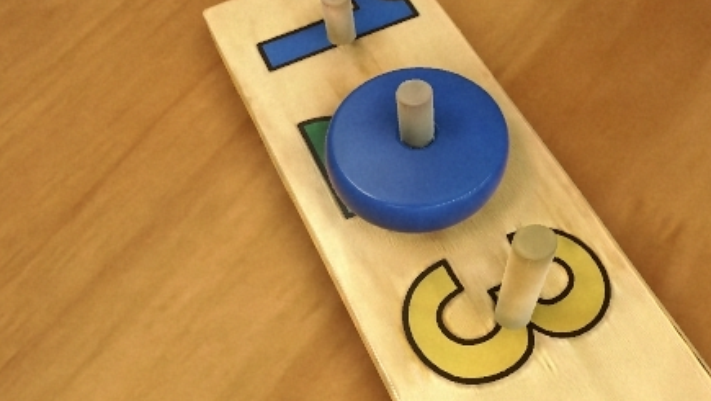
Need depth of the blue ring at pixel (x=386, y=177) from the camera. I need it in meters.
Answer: ~0.139 m
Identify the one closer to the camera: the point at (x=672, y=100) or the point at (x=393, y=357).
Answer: the point at (x=393, y=357)
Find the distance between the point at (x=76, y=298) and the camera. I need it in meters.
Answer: ~0.156 m
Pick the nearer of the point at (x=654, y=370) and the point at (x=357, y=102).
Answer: the point at (x=654, y=370)
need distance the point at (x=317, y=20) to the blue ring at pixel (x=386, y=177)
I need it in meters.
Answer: ~0.058 m
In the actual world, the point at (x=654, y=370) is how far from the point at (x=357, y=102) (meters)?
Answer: ~0.079 m
